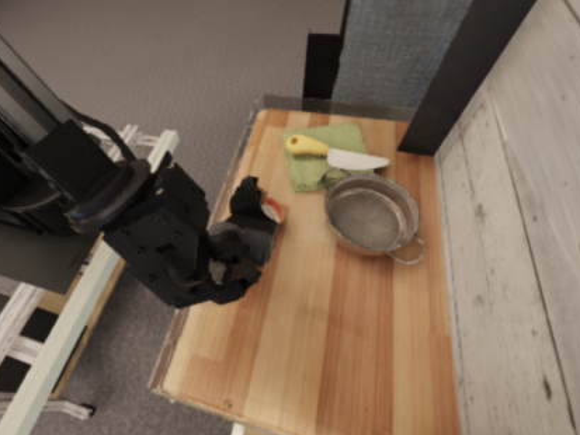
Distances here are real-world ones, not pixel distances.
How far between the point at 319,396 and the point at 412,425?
7.5 centimetres

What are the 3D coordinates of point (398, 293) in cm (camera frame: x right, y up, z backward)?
(10.4, -7.4, -33.9)

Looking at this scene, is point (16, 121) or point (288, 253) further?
point (288, 253)

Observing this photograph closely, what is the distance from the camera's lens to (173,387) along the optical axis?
0.280 m

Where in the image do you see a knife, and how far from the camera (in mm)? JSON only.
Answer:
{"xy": [370, 163], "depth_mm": 407}

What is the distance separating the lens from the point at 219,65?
1489mm

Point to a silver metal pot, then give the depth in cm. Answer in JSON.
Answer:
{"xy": [371, 212], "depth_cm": 38.2}

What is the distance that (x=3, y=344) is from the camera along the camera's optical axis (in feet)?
0.944

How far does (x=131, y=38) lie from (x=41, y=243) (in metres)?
1.854

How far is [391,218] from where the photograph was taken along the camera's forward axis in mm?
380

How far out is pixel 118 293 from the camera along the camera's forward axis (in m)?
0.895

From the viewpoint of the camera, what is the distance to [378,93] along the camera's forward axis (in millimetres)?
449

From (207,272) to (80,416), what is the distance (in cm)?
81.0

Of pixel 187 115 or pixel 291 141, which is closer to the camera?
pixel 291 141

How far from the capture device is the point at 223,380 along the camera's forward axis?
287 mm

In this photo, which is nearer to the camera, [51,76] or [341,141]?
[341,141]

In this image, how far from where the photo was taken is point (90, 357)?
80.8cm

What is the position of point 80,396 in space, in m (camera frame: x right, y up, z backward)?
(-0.566, -0.476, -0.764)

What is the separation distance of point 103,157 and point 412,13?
1.245 feet
